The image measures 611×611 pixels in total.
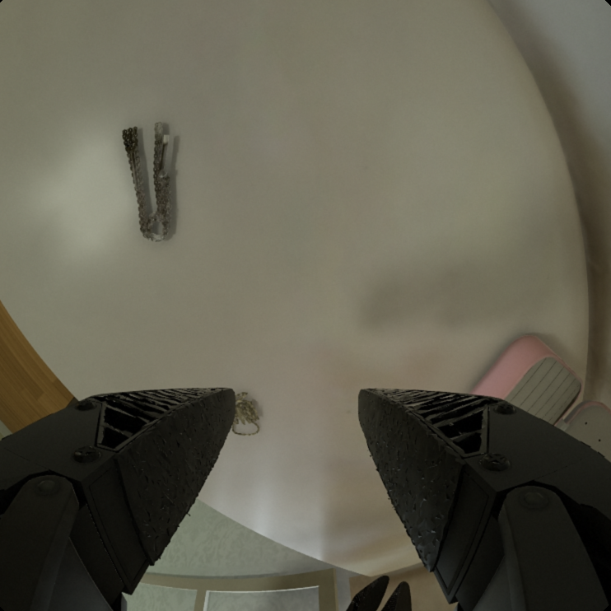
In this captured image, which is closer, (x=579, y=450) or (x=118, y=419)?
(x=579, y=450)

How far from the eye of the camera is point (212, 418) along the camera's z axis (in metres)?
0.078

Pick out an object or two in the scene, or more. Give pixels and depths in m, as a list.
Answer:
- braided chain jewelry (146, 226): 0.140 m
- thin chain necklace (249, 413): 0.191 m

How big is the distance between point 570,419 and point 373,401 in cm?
24.9

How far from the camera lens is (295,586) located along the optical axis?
1.501 feet

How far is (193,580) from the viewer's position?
1.822 feet

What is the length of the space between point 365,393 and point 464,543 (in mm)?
65

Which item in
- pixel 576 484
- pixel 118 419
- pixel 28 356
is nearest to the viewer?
pixel 576 484

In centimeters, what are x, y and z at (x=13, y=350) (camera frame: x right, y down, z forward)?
(-162.0, 25.1, 105.2)

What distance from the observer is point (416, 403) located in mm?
66

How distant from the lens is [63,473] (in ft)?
0.086

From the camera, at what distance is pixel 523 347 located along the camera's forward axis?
16.6 cm

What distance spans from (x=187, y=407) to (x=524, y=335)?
22.0cm

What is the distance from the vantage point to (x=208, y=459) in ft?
0.237

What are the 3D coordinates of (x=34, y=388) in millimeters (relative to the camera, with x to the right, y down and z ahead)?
(-1573, 484, 1157)

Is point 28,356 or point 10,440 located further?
point 28,356

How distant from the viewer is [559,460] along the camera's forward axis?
2.8 centimetres

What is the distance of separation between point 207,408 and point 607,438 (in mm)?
296
